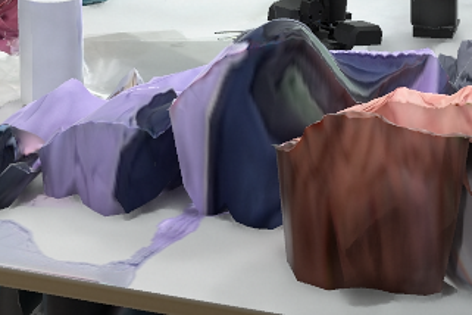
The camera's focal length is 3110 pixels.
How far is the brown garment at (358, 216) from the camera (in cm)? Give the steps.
Real size ≈ 21.1 cm
Opposite edges: (346, 288), (376, 113)
Apparent size = √((376 - 346)² + (288 - 113)²) = 178 px
Depth = focal length · real size / apparent size = 3110 · 21.1 / 178 = 368.7 cm
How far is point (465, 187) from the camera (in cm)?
369.8
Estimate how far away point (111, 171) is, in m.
3.989
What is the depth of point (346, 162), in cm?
368.2
